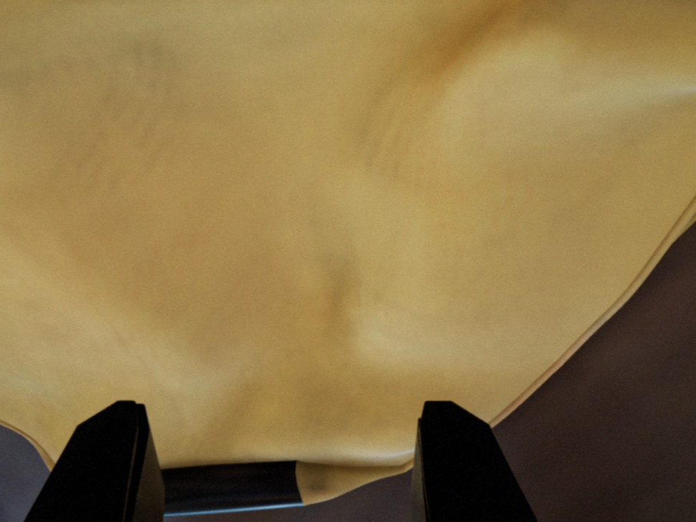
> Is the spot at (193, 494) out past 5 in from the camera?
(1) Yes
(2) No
(1) Yes
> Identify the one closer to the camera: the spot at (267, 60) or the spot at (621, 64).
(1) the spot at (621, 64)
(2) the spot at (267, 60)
(1) the spot at (621, 64)
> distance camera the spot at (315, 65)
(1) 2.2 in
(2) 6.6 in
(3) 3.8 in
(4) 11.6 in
(2) 6.6 in
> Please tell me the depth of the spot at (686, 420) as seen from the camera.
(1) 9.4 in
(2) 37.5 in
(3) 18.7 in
(1) 9.4 in
